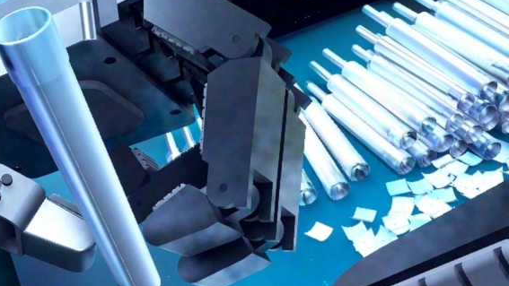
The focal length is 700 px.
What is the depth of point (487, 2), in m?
0.565
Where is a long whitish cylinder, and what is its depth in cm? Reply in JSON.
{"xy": [382, 97], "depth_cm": 53.2}
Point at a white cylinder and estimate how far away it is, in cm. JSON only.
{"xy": [478, 51], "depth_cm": 51.3}
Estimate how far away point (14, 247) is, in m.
0.262
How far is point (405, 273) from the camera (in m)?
0.068
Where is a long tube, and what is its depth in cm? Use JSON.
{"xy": [38, 66], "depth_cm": 17.7}
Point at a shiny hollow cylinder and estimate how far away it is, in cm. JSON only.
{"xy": [428, 153], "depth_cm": 51.9}
